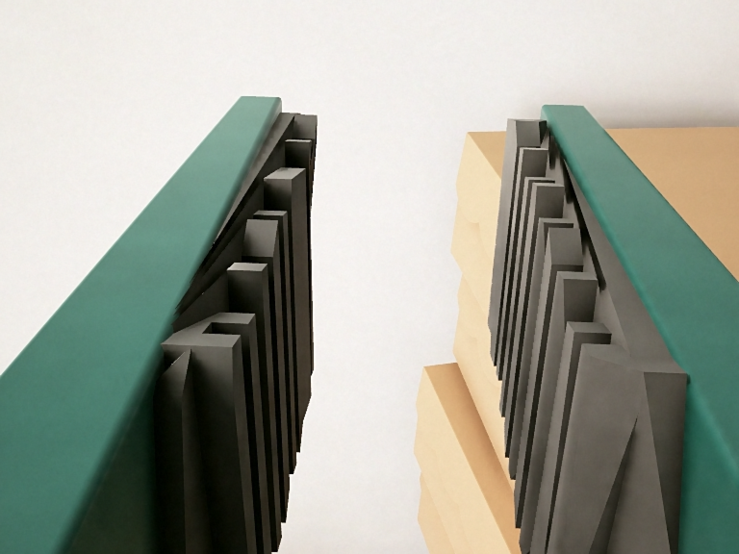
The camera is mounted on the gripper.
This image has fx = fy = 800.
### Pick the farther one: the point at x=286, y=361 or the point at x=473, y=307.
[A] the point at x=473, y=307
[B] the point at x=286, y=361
A

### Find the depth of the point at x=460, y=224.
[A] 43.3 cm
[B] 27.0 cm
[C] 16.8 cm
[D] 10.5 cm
A

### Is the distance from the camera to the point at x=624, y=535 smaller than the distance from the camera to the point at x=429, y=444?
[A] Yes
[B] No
A

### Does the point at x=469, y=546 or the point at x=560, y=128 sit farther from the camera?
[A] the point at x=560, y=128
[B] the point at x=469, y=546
B

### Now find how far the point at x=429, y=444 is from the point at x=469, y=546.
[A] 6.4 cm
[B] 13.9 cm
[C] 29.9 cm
A

